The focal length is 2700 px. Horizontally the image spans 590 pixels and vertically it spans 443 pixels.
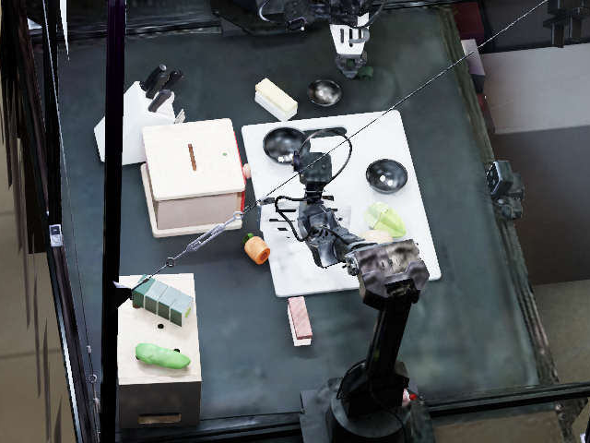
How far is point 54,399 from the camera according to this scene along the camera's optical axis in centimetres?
515.0

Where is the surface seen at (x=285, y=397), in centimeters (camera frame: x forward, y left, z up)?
(426.5, 1.5, -27.8)

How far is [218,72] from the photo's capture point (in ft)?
15.318

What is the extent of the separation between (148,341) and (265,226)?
0.861 feet

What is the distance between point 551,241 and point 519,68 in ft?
1.282

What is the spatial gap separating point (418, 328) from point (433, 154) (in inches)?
14.31

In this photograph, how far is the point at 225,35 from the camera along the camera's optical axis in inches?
185.04

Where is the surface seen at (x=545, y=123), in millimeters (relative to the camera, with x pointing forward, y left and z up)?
(4970, -461, 181)

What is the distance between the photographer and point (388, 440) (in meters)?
4.115

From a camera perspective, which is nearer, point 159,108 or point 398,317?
point 398,317

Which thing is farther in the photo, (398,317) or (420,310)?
(420,310)

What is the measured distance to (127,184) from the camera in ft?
14.796

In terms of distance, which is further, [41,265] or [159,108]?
[41,265]

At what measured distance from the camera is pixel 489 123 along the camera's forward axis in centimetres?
491.0

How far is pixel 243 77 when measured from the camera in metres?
4.664

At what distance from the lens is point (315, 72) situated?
468.0cm

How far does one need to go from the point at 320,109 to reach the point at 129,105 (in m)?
0.355
